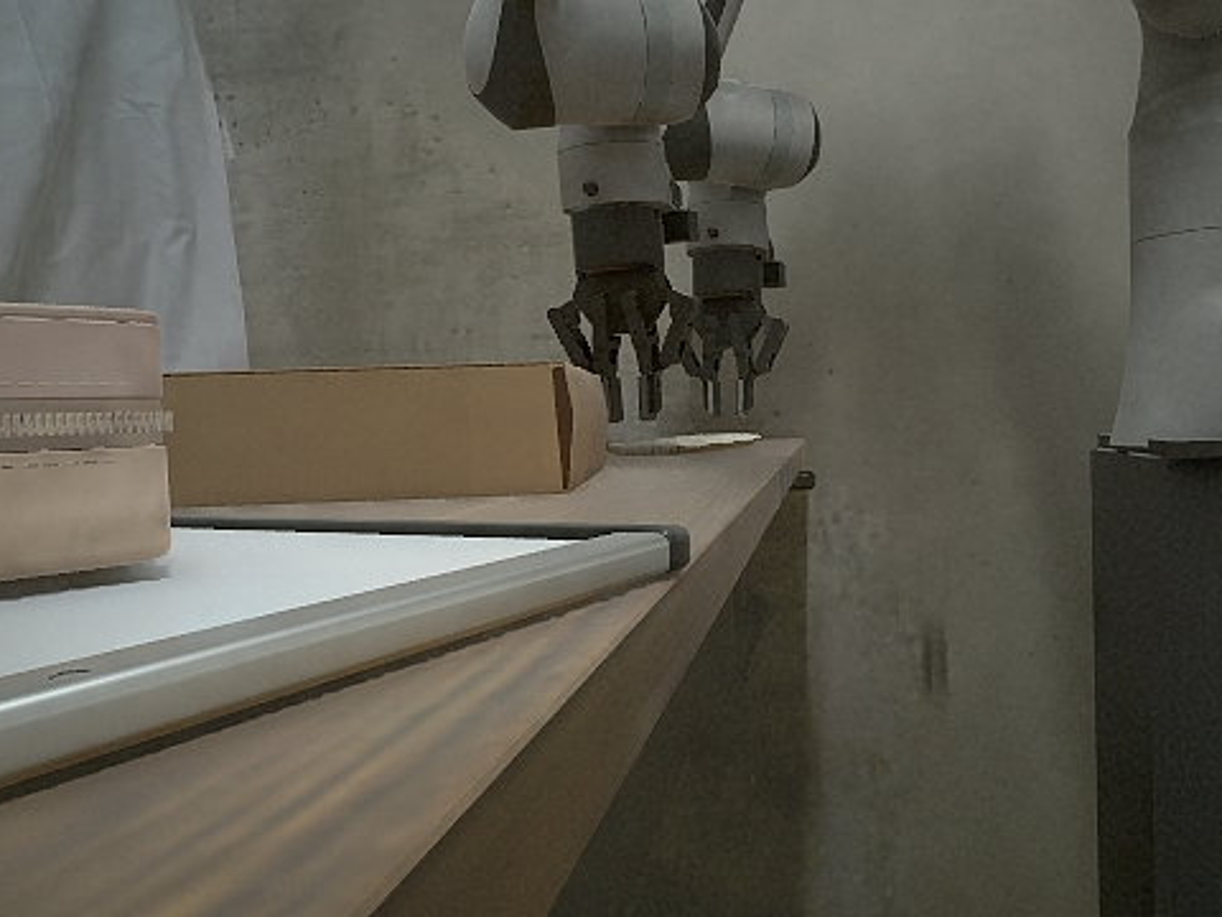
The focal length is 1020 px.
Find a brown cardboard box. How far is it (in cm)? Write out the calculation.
Location: (294, 426)
Opposite edges: (382, 367), (387, 498)
Apparent size = sqrt((387 - 382)^2 + (498 - 367)^2) = 131 px
Real size: about 6.3 cm
Depth = focal length * real size / apparent size = 1020 * 6.3 / 131 = 49.1 cm
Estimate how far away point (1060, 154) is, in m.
1.190
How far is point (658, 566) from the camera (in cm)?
22.6
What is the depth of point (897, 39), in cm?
121.8
